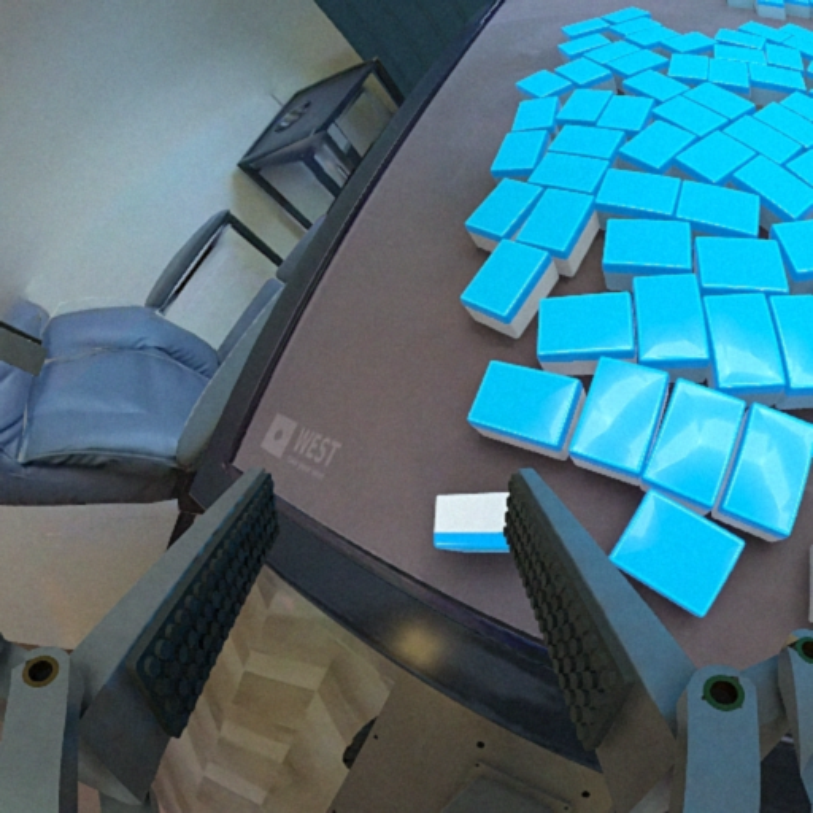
how much sideways and how much vertical for the gripper to target the point at (543, 259)
Right: 8.4 cm, then up: 8.2 cm.
Quick check: fingertips to the mahjong tile located at (688, 462), along the approach axis, how far?
Approx. 2.8 cm.
Can you confirm the mahjong tile located at (688, 462) lies to the right of the end effector?
Yes.
How far to the left or right of where the gripper is pointing is the point at (683, 534)?
Right: 11.7 cm.
